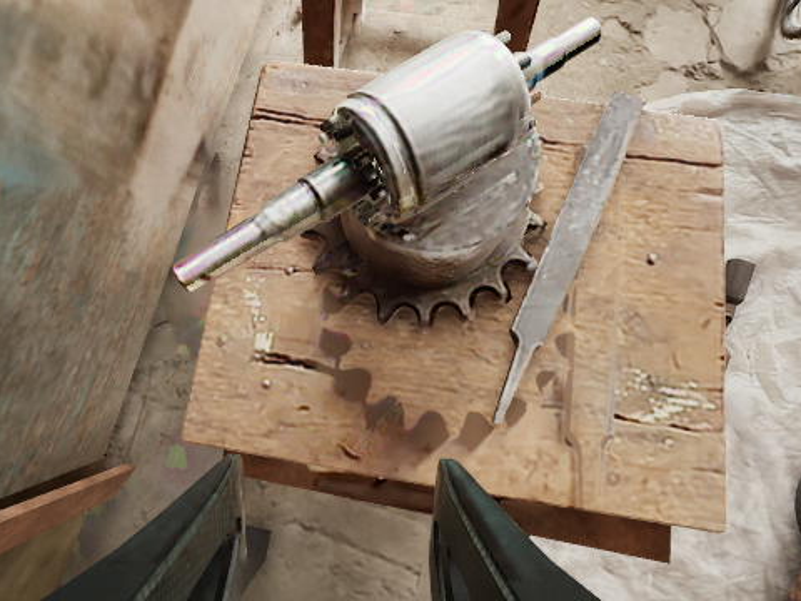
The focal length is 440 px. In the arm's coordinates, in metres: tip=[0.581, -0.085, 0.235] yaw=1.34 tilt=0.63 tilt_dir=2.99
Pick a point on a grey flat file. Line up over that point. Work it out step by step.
Grey flat file: at (601, 171)
Going straight down, the gripper lands at: (360, 430)
Offset right in the picture ≈ 0.149 m
Offset up in the picture ≈ 0.159 m
Picture right, in the arm's axes = (cos(yaw), sin(yaw)) = (cos(1.34), sin(1.34)) = (0.229, 0.973)
Picture up, in the arm's axes = (-sin(yaw), cos(yaw)) = (-0.973, 0.229)
Move = offset right · picture right + offset up · picture up = 0.149 · (0.229, 0.973) + 0.159 · (-0.973, 0.229) = (-0.121, 0.181) m
Target = tip + move = (0.581, -0.085) + (-0.121, 0.181) = (0.460, 0.096) m
Length of the move = √((-0.121)² + 0.181²) = 0.218 m
Already lined up (within 0.02 m)? 0.218 ≥ 0.02, so no
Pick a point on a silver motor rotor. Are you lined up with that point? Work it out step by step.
Silver motor rotor: at (436, 124)
Going straight down, the gripper lands at: (360, 430)
Offset right in the picture ≈ 0.028 m
Offset up in the picture ≈ 0.112 m
Picture right, in the arm's axes = (cos(yaw), sin(yaw)) = (cos(1.34), sin(1.34)) = (0.229, 0.973)
Picture up, in the arm's axes = (-sin(yaw), cos(yaw)) = (-0.973, 0.229)
Move = offset right · picture right + offset up · picture up = 0.028 · (0.229, 0.973) + 0.112 · (-0.973, 0.229) = (-0.103, 0.053) m
Target = tip + move = (0.581, -0.085) + (-0.103, 0.053) = (0.478, -0.032) m
Length of the move = √((-0.103)² + 0.053²) = 0.116 m
Lined up (within 0.02 m)? 0.116 ≥ 0.02, so no
